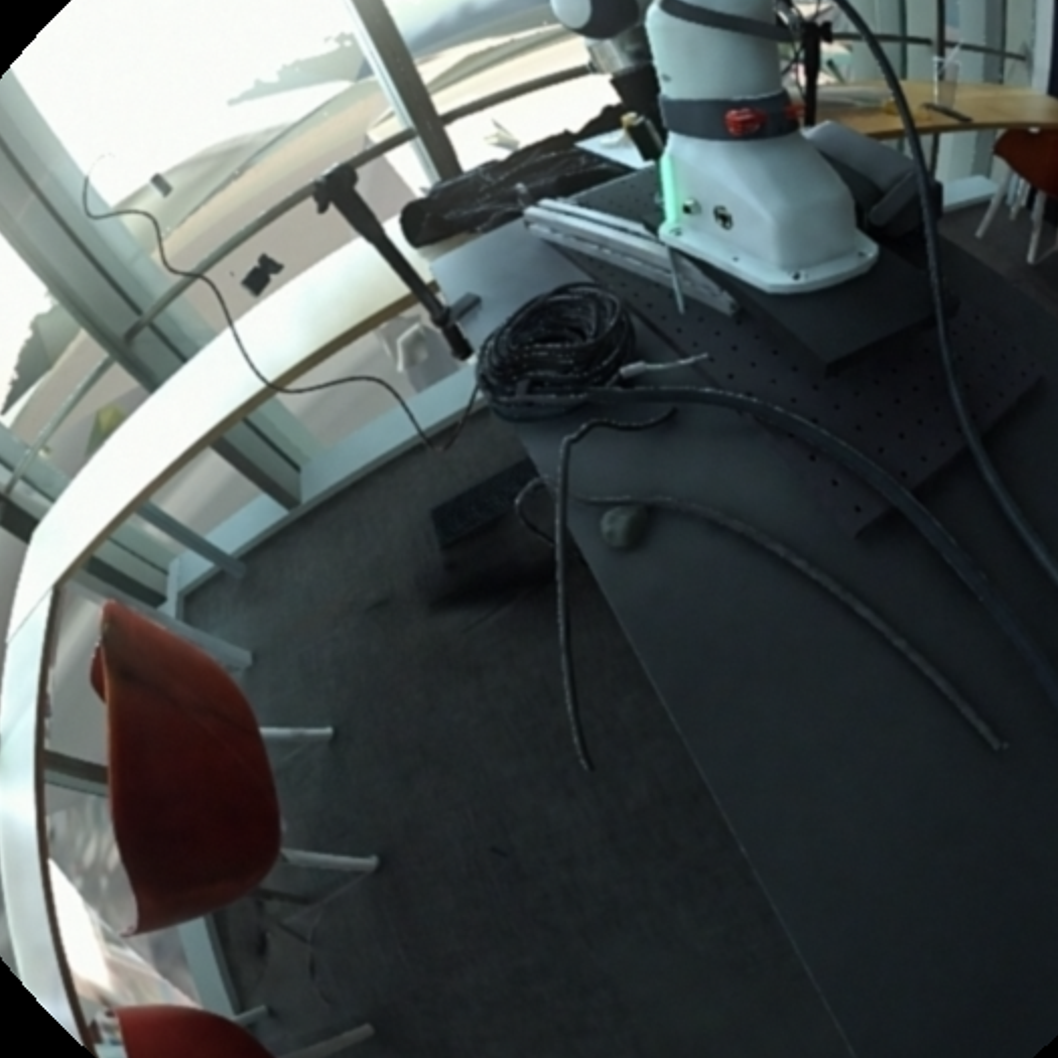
Q: What would you say the width of the black cable coil near 514,351 is? No need to be exact.
A: roughly 15 cm
Q: Between the chair near 164,708 and the black cable coil near 514,351, which is further from where the shot was taken?
A: the chair
